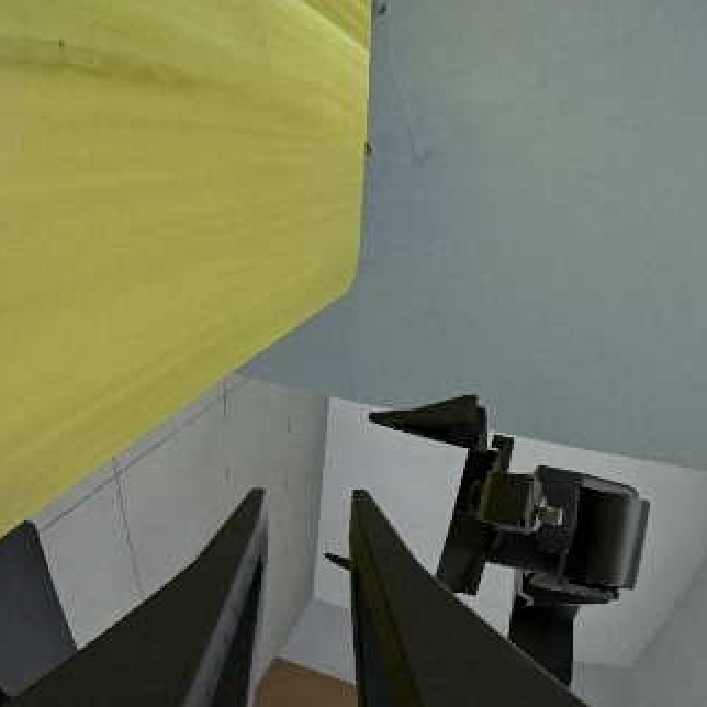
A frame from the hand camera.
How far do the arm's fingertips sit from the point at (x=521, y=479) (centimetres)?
14.6 centimetres.
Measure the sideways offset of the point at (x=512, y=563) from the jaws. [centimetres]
Right: 12.7 centimetres.
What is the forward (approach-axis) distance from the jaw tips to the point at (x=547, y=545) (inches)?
3.8 inches.
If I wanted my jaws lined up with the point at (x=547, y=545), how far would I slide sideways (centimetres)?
Right: 14.0 centimetres.
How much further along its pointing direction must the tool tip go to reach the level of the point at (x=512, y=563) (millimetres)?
105 millimetres.
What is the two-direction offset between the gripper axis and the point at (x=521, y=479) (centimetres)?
Right: 9.8 centimetres; down: 6.9 centimetres.
